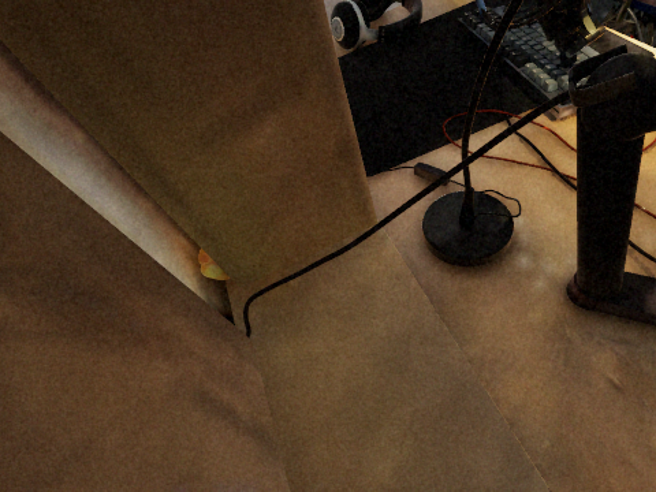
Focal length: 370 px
Operator: Estimate the distance between the camera and point 492,287. Report lengths in inches. Answer in JSON.
Robot: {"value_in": 18.2}
Operator: am i right that the power cable seen at 543,110 is further from camera than the black gooseneck lamp seen at 483,239
Answer in JSON.
Robot: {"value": false}
Operator: How much distance lies between the black gooseneck lamp seen at 483,239 and the power cable seen at 543,110, point to point? Report lengths in inches. Answer in JSON.
Robot: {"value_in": 9.5}
Operator: Could you check which is nearer to the camera, point 324,171 or point 554,25? Answer in JSON.
Robot: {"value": "point 324,171"}
Operator: Distance of point 438,356 from the lens? Report lengths in inches. Answer in JSON.
Robot: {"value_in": 16.4}
